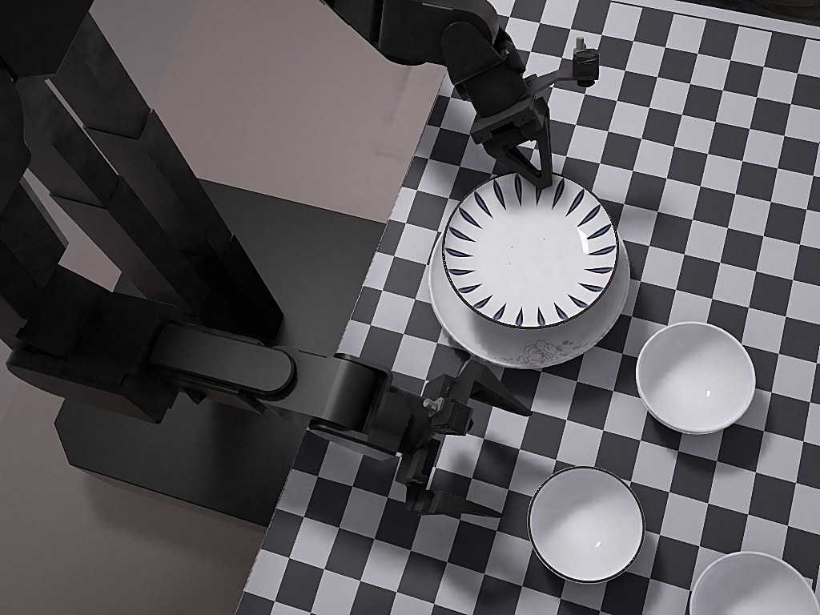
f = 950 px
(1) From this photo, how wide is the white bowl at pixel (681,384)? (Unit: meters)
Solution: 0.116 metres.
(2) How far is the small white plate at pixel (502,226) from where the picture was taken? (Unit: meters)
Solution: 1.005 metres.
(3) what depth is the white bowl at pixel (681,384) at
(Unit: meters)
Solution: 1.005 metres.
